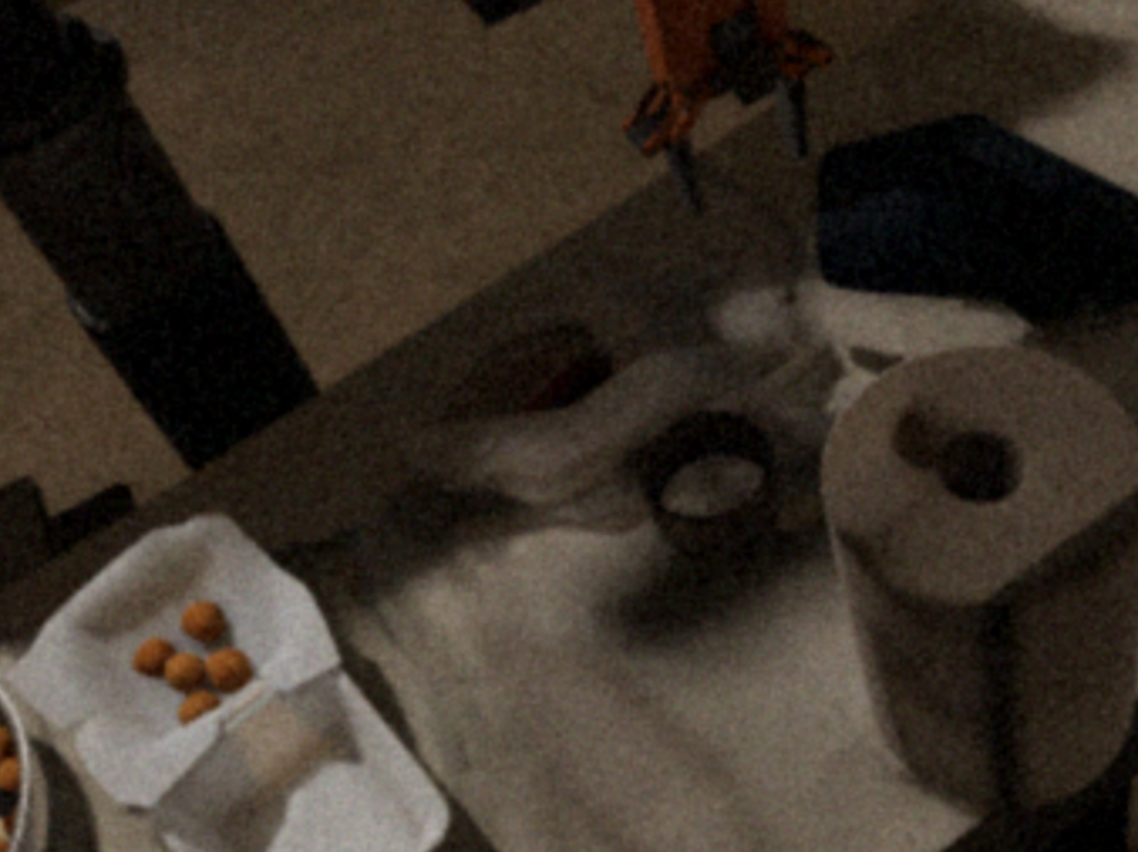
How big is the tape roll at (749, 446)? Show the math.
Physical span ≈ 9.6 cm
Edge pixels: (688, 414), (735, 555)
Span in the image = sqrt((735 - 688)^2 + (555 - 414)^2) = 149 px
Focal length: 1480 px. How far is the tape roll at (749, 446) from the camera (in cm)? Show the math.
Depth = focal length * physical span / span in the image = 1480 * 9.6 / 149 = 95.4 cm
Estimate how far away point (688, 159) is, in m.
0.93
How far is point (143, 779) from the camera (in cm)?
86.5
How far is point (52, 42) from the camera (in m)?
1.15
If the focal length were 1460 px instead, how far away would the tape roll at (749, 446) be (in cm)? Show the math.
Depth = focal length * physical span / span in the image = 1460 * 9.6 / 149 = 94.1 cm
